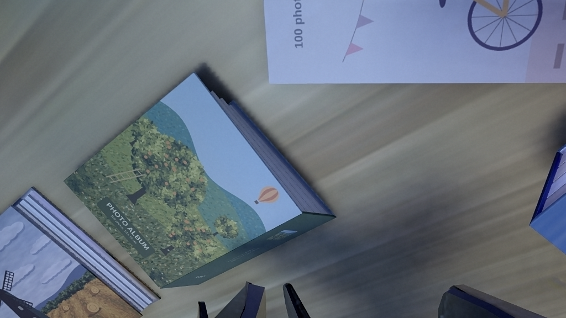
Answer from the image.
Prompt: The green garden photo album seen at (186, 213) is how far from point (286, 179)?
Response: about 3.6 inches

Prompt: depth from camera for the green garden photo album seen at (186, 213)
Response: about 14.2 inches

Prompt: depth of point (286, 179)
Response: about 13.4 inches

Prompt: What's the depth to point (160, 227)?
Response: about 14.8 inches

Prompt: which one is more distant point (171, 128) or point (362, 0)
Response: point (171, 128)

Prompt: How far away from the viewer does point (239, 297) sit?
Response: about 3.6 inches

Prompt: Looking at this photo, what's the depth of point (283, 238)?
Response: about 14.9 inches

